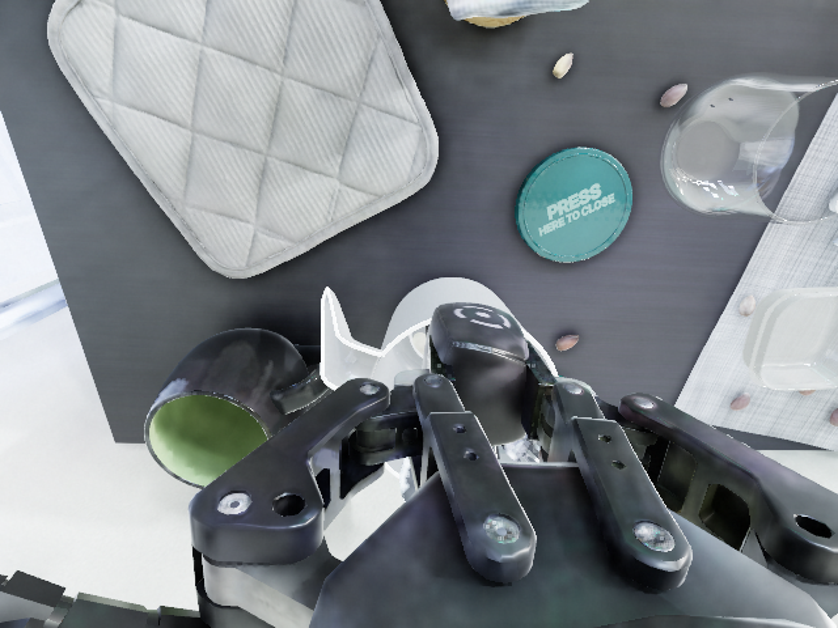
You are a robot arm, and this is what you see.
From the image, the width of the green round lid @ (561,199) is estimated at 4 in.
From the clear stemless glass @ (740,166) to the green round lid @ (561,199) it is 5 in.
